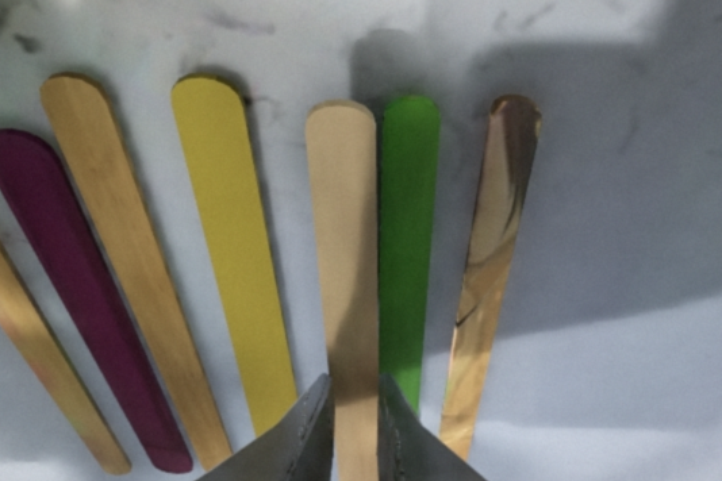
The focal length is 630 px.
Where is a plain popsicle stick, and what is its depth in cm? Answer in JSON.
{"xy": [327, 137], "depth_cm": 9.3}
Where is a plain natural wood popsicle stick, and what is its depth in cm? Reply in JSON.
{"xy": [89, 147], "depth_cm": 10.9}
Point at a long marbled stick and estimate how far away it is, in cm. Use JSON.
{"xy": [479, 312], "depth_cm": 13.9}
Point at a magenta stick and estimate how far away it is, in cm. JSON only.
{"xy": [54, 216], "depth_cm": 12.1}
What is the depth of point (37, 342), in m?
0.151
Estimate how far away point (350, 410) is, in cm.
15.2
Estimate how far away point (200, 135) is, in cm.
10.6
